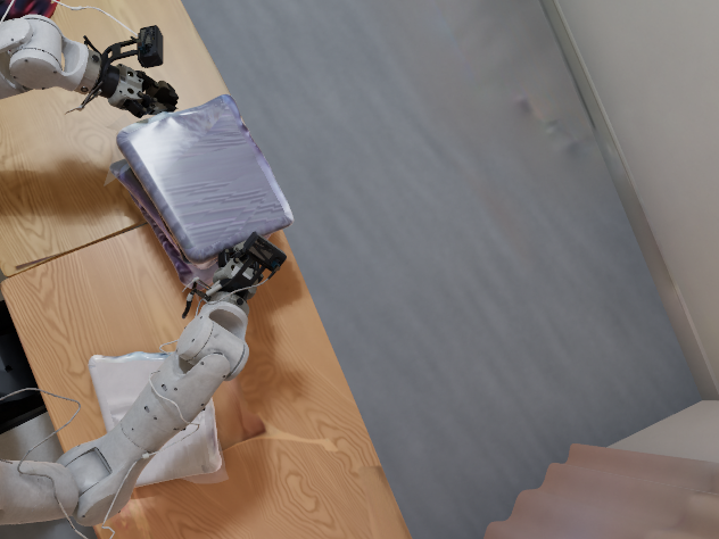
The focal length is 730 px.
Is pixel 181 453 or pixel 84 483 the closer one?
pixel 84 483

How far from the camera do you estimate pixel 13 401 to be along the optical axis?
73.48 inches

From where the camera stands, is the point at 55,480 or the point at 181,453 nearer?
the point at 55,480

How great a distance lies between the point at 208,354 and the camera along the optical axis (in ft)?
3.742

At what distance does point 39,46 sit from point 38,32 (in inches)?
1.12

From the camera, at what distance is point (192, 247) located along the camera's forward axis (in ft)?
4.255

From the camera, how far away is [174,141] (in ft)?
4.361

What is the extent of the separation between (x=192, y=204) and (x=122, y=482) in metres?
0.495

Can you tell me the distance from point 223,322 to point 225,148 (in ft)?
1.106

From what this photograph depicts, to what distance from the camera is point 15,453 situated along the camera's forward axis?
1764mm

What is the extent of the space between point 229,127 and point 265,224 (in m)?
0.190

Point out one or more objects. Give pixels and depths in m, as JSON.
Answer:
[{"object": "lavender-grey packet", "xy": [240, 187], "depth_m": 1.352}]

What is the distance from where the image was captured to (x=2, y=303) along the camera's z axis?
1822 mm

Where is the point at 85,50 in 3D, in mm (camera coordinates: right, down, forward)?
(-457, -363, 1220)

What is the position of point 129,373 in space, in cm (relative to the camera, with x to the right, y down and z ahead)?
(-46.2, 20.8, 144.1)

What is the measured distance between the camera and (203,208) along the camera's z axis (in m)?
1.320

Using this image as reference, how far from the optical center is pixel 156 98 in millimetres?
1321

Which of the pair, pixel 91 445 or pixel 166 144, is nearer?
pixel 91 445
